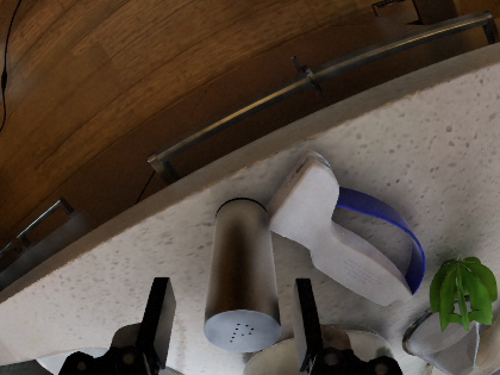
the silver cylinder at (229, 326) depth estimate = 114mm
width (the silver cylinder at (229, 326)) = 30mm
